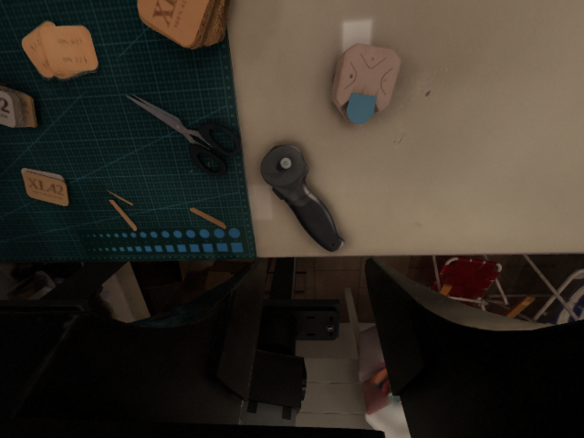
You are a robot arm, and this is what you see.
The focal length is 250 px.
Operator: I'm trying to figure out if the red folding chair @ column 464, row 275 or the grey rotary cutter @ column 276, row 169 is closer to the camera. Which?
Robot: The grey rotary cutter.
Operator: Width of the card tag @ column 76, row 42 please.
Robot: 5.5 cm.
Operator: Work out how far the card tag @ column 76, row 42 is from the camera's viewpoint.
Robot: 27.5 cm.
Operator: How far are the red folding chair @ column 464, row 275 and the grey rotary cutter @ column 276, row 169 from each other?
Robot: 149.3 cm.
